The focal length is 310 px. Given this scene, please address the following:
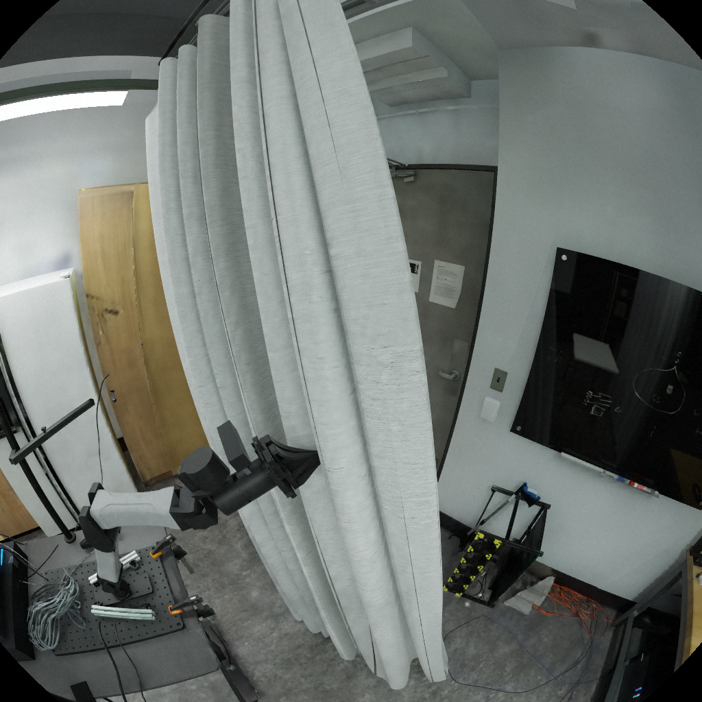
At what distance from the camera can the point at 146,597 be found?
551mm

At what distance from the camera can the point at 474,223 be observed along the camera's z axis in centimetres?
163.8

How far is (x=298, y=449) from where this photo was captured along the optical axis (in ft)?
1.68

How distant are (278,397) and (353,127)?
440 millimetres

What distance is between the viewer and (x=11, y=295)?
0.88 m

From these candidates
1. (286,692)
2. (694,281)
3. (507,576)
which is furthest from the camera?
(507,576)

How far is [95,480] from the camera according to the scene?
1.46m

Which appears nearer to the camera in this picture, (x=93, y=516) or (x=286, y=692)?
(x=93, y=516)

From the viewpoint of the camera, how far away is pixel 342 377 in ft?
1.49

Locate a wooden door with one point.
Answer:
(117,314)

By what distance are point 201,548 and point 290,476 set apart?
5.831 ft

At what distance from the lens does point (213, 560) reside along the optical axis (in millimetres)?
1534

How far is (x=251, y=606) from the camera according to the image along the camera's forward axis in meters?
1.29

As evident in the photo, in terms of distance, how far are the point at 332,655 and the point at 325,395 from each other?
1.62 meters

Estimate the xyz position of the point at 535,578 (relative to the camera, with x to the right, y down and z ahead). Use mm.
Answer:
(1193, 1477, 1411)

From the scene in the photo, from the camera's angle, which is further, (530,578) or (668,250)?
(530,578)

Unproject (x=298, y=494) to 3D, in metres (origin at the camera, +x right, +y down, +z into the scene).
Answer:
(-0.139, 0.381, 0.768)

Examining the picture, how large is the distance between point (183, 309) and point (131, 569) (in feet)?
2.63
